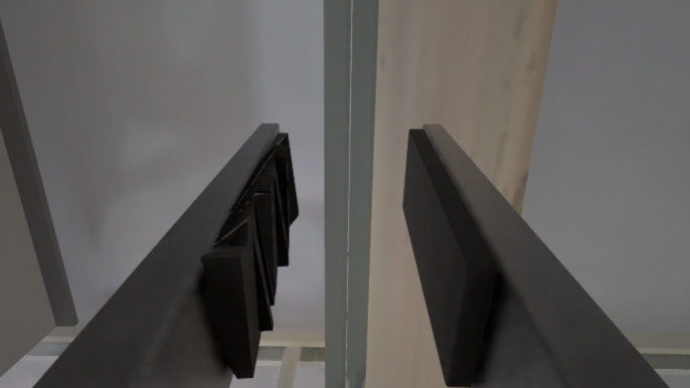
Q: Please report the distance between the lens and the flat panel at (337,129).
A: Approx. 7.1 centimetres
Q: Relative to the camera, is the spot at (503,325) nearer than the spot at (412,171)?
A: Yes
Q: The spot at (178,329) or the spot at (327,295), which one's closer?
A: The spot at (178,329)
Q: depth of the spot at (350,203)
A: Approx. 8.0 centimetres
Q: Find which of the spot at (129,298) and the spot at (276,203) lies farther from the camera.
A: The spot at (276,203)
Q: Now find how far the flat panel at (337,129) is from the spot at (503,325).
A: Approx. 4.4 centimetres
